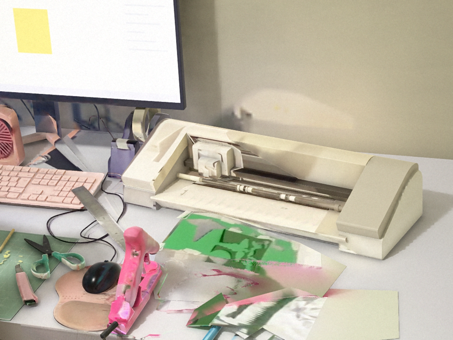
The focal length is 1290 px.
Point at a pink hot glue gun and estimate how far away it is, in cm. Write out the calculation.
Position in the image: (133, 268)
Edges: (115, 297), (145, 232)
Size in pixels = √((145 - 115)² + (297 - 232)²) = 72 px
Physical size ≈ 12.5 cm
Distance = focal length × physical size / size in pixels = 1290 × 12.5 / 72 = 224.0 cm
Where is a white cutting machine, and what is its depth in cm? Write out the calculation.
Position in the image: (258, 194)
Edges: (130, 162), (421, 215)
Size in pixels = √((421 - 130)² + (215 - 162)²) = 296 px
Physical size ≈ 59.3 cm
Distance = focal length × physical size / size in pixels = 1290 × 59.3 / 296 = 258.4 cm
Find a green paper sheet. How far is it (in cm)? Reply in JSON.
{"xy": [223, 262], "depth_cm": 234.6}
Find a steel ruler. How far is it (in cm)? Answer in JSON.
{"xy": [86, 199], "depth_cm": 260.2}
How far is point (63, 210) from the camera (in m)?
2.609
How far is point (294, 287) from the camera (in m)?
2.268
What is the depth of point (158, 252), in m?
2.392
